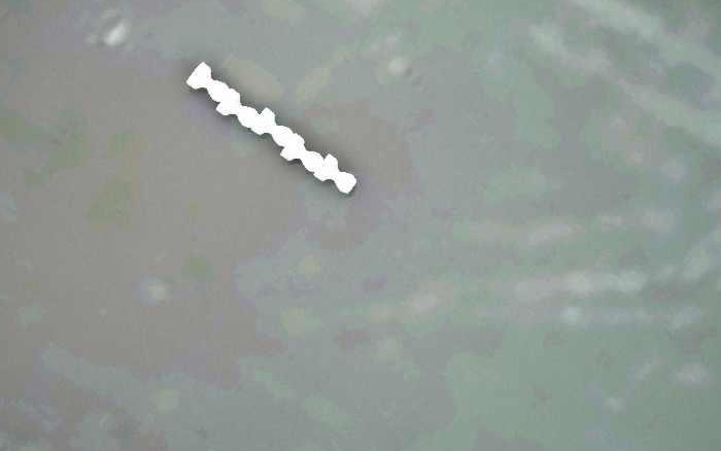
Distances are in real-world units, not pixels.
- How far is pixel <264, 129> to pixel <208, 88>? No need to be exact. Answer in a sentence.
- They're about 3 cm apart.
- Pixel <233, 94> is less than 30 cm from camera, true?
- No.
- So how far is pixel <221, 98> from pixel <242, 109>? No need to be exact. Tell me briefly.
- ~1 cm
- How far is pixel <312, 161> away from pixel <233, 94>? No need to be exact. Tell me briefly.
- Best guess: 4 cm.
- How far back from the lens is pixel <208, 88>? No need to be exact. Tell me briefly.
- 75 cm.
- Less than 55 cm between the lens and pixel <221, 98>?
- No.
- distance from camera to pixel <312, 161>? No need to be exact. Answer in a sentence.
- I'd estimate 75 cm.
